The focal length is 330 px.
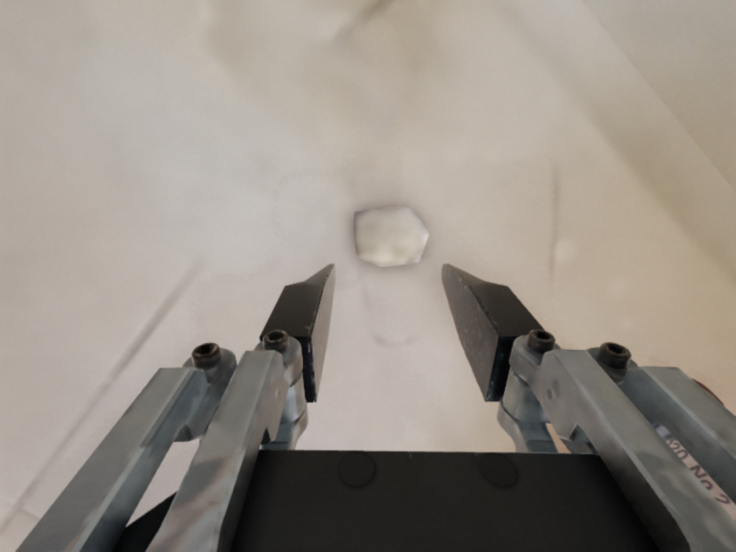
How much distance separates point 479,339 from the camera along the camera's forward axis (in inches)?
3.53

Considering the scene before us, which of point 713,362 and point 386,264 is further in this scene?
point 713,362

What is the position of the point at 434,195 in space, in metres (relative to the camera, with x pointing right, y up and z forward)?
(0.032, 0.039, 0.160)

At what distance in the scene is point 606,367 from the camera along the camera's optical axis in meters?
0.07

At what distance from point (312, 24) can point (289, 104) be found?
0.108 ft

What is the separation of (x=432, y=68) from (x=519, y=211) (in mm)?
77

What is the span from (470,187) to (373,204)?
0.05 m

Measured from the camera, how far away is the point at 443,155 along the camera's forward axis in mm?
155

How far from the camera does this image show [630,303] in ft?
0.58

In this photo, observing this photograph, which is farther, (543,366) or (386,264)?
(386,264)

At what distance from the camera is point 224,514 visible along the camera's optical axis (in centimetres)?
3.4

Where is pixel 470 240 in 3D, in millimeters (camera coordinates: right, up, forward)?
(51, 18, 166)

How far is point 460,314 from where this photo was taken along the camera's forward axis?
0.11m

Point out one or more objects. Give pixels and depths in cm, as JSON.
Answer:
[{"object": "pale flat fragment", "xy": [378, 227], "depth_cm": 15.9}]

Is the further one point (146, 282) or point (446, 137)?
point (146, 282)

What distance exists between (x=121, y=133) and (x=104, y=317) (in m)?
0.10

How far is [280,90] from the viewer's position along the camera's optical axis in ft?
0.48

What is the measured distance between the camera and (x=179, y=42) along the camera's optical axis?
142 mm
